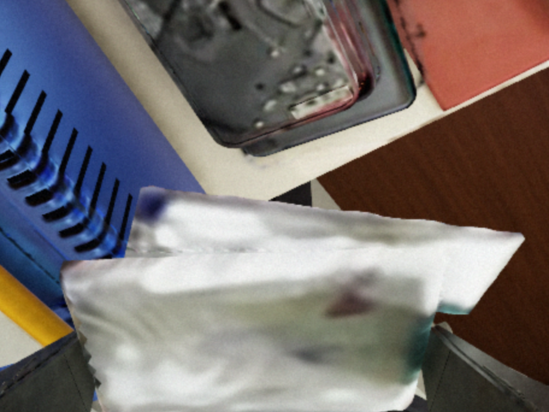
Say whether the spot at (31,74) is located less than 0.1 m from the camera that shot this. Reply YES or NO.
NO
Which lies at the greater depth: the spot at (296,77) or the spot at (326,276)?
Ranking the spot at (296,77) and the spot at (326,276) by depth, the farther comes out as the spot at (296,77).
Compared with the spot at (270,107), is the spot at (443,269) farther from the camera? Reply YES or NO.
NO
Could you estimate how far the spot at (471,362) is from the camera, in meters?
In this image, the depth of the spot at (471,362) is roughly 0.118 m.
